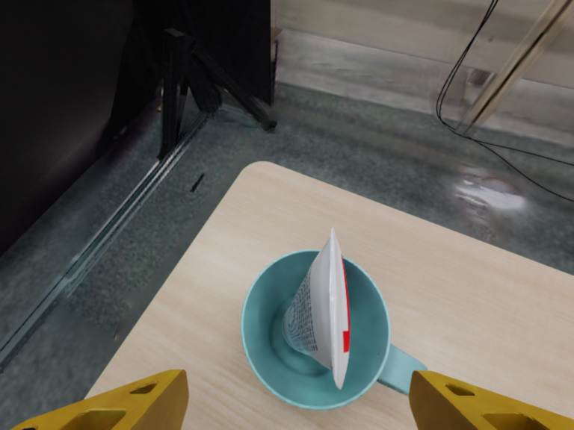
**Distance from the white toothpaste tube at pixel (323, 321) to pixel (513, 328)? Use a full sentence.**
Taking depth into account, pixel (513, 328) and the white toothpaste tube at pixel (323, 321) are 23.8 centimeters apart.

**Distance from pixel (216, 297) to pixel (232, 89)? Use a full sentence.**
Taking depth into account, pixel (232, 89) and pixel (216, 297) are 111.0 centimeters apart.

**Distance from pixel (188, 328) to pixel (149, 403)? Use a full sentence.**
Taking depth into account, pixel (149, 403) and pixel (188, 328) are 20.3 centimeters apart.

**Distance from pixel (569, 376) to pixel (52, 184)? Use a full sentence.**
Taking depth into account, pixel (52, 184) and pixel (569, 376) are 141.8 centimeters apart.

**Distance of the white toothpaste tube at pixel (323, 321) from the lens? Use a full sentence.**
The white toothpaste tube at pixel (323, 321) has a depth from the camera of 11.4 centimeters.

